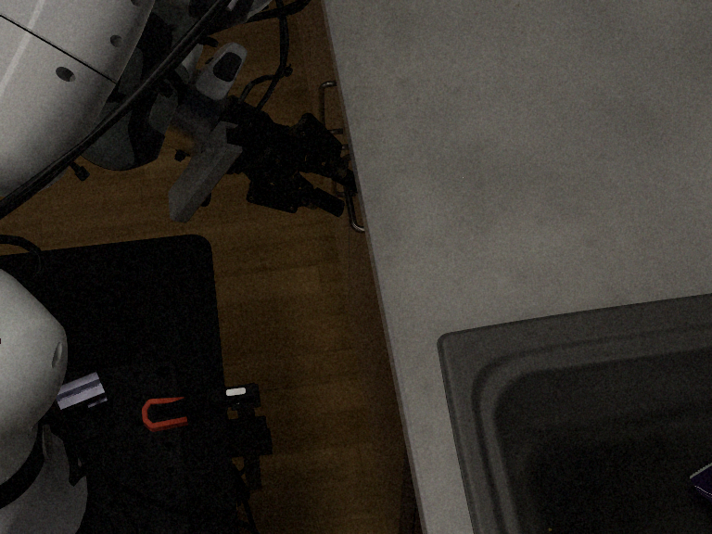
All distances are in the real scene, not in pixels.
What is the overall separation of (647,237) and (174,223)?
121.3 centimetres

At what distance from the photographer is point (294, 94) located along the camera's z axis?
2509 mm

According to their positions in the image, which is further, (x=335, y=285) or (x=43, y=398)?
(x=335, y=285)

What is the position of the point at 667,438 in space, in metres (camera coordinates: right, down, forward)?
(0.309, 0.170, 1.316)

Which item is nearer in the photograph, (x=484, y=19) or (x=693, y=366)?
(x=693, y=366)

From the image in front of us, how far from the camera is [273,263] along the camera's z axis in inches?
90.68

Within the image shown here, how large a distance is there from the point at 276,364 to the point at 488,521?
42.90 inches

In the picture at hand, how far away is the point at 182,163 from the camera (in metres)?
2.420

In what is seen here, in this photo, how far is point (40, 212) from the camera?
7.747 feet

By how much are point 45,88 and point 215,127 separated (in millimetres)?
532

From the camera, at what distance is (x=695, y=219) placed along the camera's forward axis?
1.311 meters

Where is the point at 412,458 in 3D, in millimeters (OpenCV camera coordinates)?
(50, 170, 1180)

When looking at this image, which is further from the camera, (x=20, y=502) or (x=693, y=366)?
(x=693, y=366)

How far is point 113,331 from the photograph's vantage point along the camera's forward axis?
4.211 ft

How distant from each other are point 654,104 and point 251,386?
1.734 feet

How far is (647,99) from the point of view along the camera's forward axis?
1.394 metres

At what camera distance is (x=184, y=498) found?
46.30 inches

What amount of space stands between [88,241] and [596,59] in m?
1.174

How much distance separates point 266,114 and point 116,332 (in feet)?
1.006

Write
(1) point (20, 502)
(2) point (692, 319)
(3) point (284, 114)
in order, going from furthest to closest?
(3) point (284, 114) > (2) point (692, 319) > (1) point (20, 502)

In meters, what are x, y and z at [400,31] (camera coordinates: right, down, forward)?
(0.048, -0.256, 1.445)

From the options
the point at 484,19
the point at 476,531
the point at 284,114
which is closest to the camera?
the point at 476,531

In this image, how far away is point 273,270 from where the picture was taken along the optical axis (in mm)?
2296
